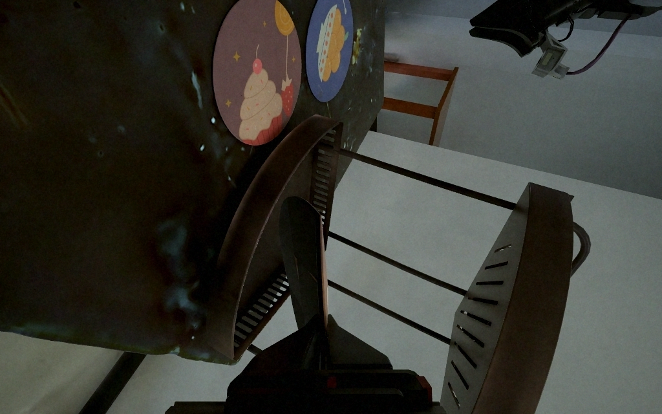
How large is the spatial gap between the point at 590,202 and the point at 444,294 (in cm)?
78.8

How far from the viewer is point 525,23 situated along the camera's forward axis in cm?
52.2

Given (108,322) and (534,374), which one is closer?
(534,374)

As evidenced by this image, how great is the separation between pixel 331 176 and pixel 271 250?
14.5cm

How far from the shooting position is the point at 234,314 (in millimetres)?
338

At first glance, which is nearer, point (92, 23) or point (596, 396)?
point (92, 23)

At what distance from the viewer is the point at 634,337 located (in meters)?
1.005

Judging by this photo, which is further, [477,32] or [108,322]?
[477,32]

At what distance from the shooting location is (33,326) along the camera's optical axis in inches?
8.34

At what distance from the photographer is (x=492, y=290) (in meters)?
0.318

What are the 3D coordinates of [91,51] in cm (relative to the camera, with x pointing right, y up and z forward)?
(-15.4, 10.0, 19.2)

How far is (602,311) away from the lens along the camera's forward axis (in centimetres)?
106.0

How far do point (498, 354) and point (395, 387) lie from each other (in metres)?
0.211

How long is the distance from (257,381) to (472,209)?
4.639 ft

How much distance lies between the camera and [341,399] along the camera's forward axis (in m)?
0.081

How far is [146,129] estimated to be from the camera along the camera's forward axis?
241 mm

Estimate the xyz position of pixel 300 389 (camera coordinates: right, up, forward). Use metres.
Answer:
(-0.008, -0.052, 0.084)

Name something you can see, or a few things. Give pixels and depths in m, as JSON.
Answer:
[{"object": "dark brown rack", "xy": [509, 363], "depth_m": 0.244}, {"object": "blue round mat", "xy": [321, 77], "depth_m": 0.462}]
